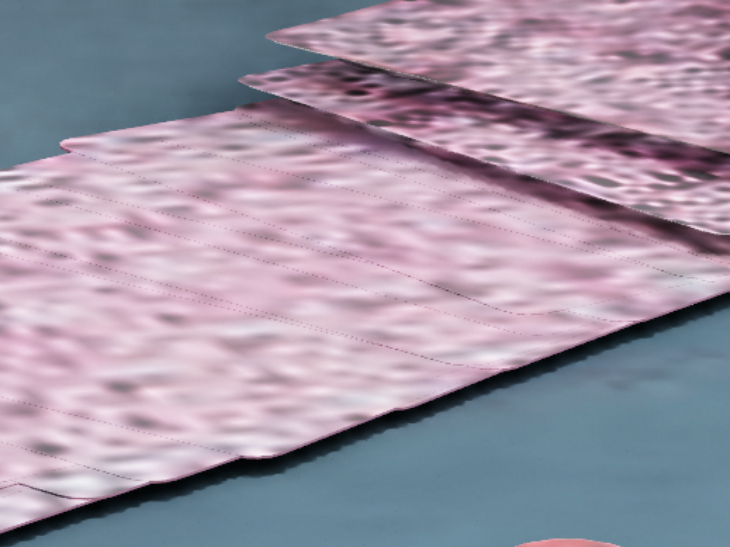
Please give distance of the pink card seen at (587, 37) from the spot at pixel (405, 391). approximately 0.125 m
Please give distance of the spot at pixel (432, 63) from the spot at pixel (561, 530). approximately 0.148 m
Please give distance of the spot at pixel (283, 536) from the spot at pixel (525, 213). approximately 0.110 m
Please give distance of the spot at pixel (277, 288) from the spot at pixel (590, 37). approximately 0.095 m
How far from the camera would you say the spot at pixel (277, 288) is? approximately 0.581 m
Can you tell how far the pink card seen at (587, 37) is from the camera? approximately 0.663 m
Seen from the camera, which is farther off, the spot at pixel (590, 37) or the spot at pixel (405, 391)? the spot at pixel (590, 37)
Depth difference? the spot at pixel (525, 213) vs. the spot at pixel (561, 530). approximately 0.099 m
